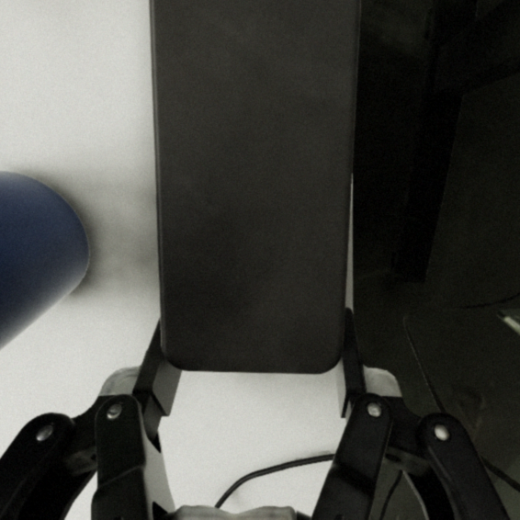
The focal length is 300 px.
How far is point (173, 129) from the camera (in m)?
0.10
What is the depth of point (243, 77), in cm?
9.7
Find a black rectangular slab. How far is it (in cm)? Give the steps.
Location: (231, 247)
Edges: (155, 182), (351, 182)
Apparent span = 351 − 155 = 196 px
True span ≈ 6.6 cm
Depth = focal length × true span ÷ apparent span = 300 × 6.6 ÷ 196 = 10.1 cm
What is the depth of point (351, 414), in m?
0.09
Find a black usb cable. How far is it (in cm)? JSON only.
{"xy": [331, 456], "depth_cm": 16.3}
